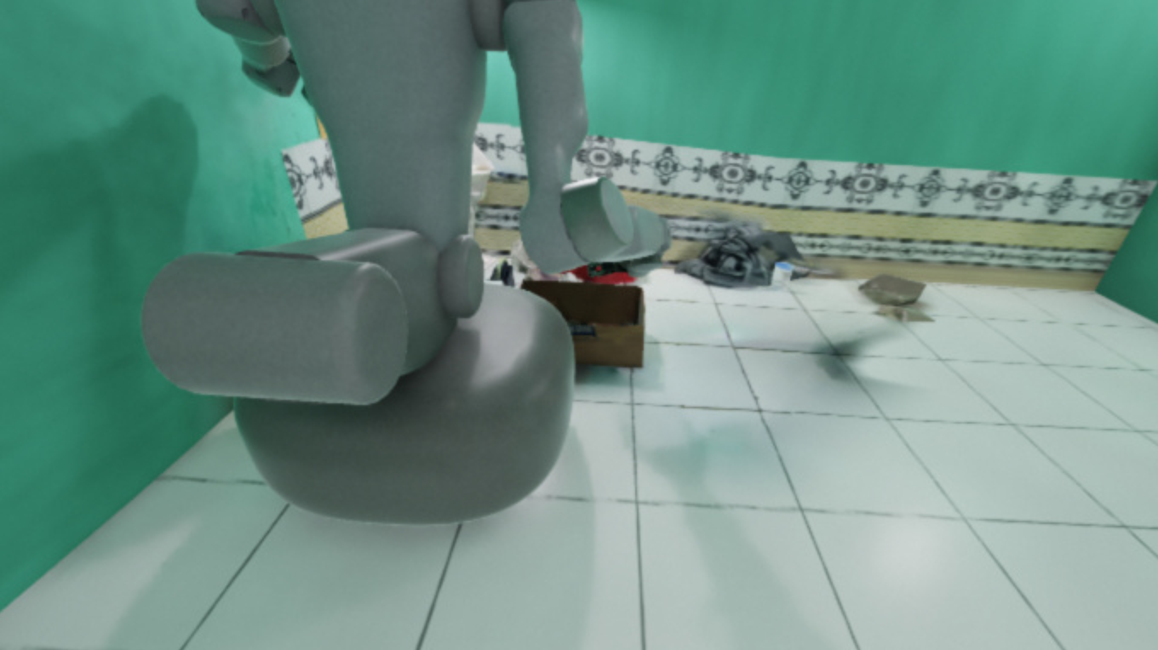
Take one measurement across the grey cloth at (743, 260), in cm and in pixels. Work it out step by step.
Real size ≈ 51.4 cm
Endpoints: (674, 266), (802, 256)
Apparent size = √((802 - 674)² + (266 - 256)²) = 128 px
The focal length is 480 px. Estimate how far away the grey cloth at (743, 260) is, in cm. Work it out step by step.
Distance from the camera = focal length · real size / apparent size = 480 · 51.4 / 128 = 192.8 cm
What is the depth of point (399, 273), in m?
0.62
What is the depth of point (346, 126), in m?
0.66
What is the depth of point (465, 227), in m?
0.82
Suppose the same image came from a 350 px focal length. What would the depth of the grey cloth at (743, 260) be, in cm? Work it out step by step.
Distance from the camera = focal length · real size / apparent size = 350 · 51.4 / 128 = 140.5 cm
